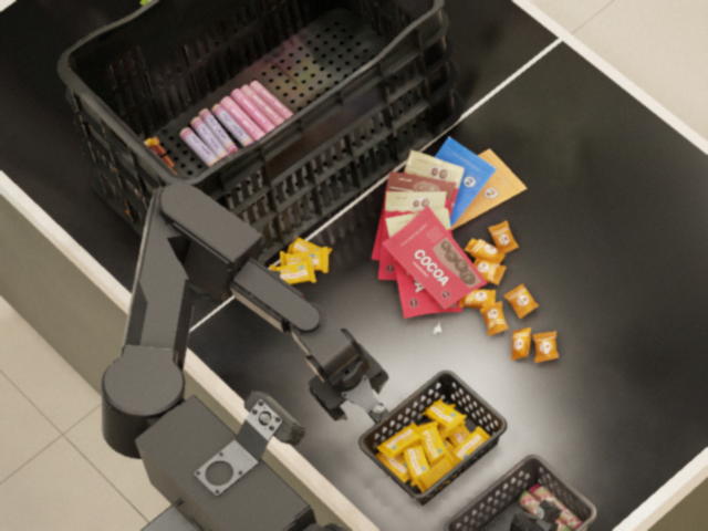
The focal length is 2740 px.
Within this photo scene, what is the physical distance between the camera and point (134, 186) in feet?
14.88

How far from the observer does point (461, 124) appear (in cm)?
475.2

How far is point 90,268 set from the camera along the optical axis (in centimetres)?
467.5

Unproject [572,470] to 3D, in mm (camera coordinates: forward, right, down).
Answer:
(4343, 347, 326)

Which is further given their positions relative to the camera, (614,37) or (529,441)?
(614,37)

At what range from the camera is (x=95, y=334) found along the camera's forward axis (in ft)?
16.66

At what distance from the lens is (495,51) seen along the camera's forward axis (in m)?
4.83

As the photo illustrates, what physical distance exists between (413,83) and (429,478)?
2.266ft

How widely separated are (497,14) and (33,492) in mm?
1354

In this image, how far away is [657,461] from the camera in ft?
14.22

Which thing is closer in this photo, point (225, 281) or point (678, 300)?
point (225, 281)

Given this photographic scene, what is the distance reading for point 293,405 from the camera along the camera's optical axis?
4473mm

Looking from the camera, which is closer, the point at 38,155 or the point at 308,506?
the point at 308,506

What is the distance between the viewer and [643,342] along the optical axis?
4.46 metres

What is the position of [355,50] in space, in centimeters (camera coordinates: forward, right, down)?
(485.6, 0.3, -38.2)

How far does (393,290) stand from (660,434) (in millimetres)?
527

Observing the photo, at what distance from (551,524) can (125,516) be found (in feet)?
4.94

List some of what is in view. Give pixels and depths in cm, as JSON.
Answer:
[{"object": "black plastic basket", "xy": [368, 450], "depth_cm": 433.4}, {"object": "blue pouch", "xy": [461, 156], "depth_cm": 464.8}, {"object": "red pouch", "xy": [431, 239], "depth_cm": 455.4}, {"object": "yellow snack packet", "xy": [449, 423], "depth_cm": 437.3}, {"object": "orange snack", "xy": [548, 352], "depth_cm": 444.9}, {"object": "large black plastic crate", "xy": [433, 70], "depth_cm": 459.7}]
